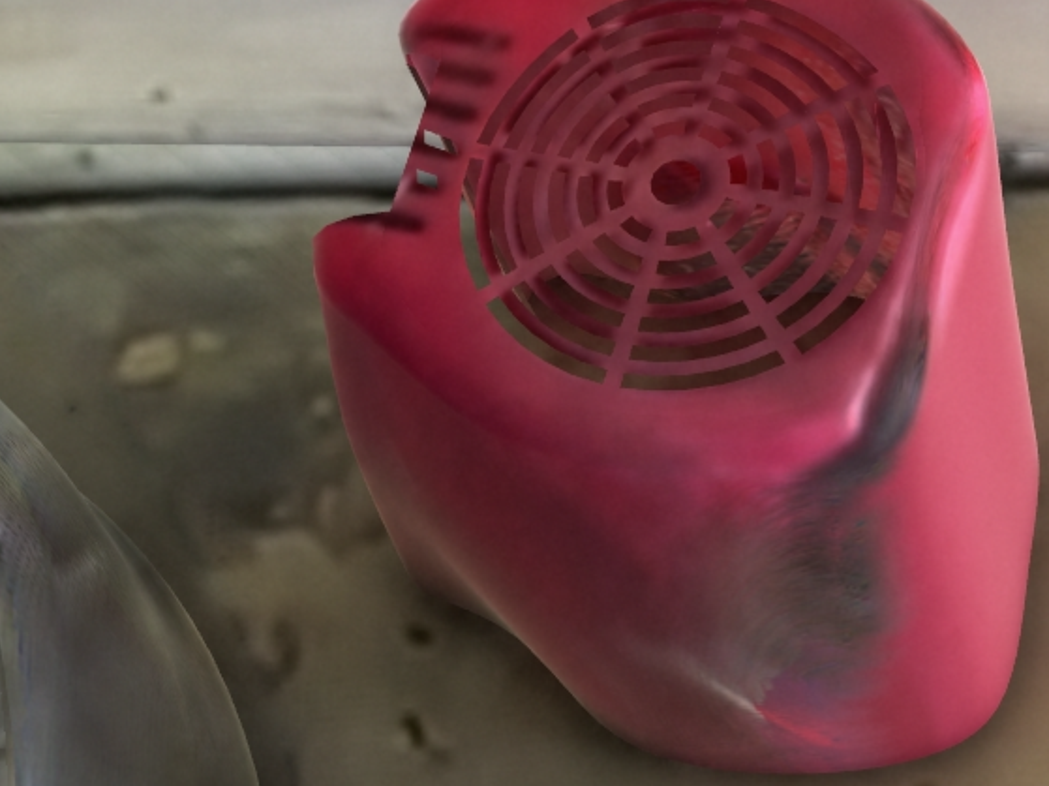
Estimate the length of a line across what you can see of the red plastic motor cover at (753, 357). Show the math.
Real span ≈ 10.1 cm
Edges: (341, 413), (1018, 322)
Apparent span = √((1018 - 341)² + (413 - 322)²) = 683 px
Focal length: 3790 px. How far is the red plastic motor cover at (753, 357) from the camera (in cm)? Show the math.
Distance from the camera = focal length × real span / apparent span = 3790 × 10.1 / 683 = 56.0 cm
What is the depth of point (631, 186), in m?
0.53
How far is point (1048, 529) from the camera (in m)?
0.61
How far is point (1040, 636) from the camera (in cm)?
59.9
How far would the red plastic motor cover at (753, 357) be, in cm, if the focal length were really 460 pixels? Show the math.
Distance from the camera = focal length × real span / apparent span = 460 × 10.1 / 683 = 6.8 cm
